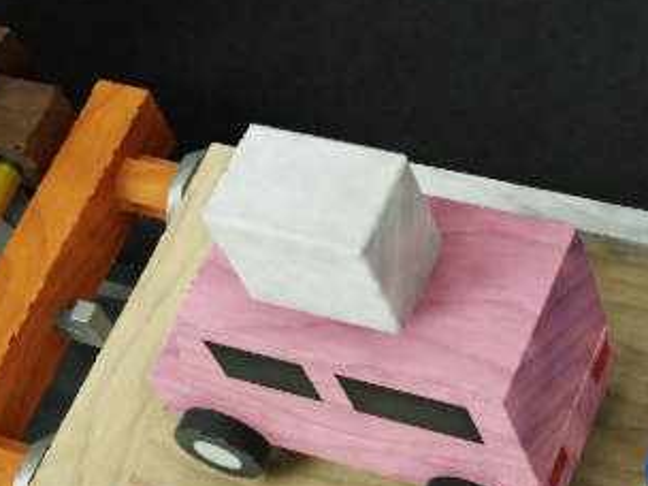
What distance separates the pink van at (465,371) from the camera?
around 237 millimetres
Quick one: depth of the surface at (146,20)?
around 426 millimetres
i need the depth for the surface at (638,354)
around 278 millimetres
Which is farther away in this picture, the surface at (369,77) or the surface at (397,452)?
the surface at (369,77)
